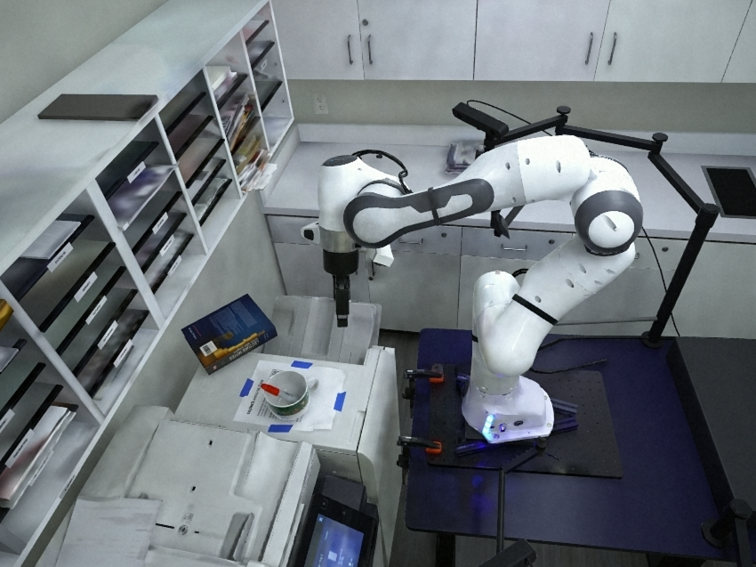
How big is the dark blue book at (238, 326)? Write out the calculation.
Physical size ≈ 24.2 cm
Endpoints: (194, 352), (264, 312)
Apparent size = √((264 - 194)² + (352 - 312)²) = 81 px
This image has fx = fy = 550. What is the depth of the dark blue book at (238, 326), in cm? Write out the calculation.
Depth = focal length × physical size / apparent size = 550 × 24.2 / 81 = 164.3 cm
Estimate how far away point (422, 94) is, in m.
2.593
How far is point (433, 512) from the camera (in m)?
1.252
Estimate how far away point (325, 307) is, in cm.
182.7
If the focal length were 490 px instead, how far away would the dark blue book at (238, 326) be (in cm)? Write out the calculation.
Depth = focal length × physical size / apparent size = 490 × 24.2 / 81 = 146.4 cm
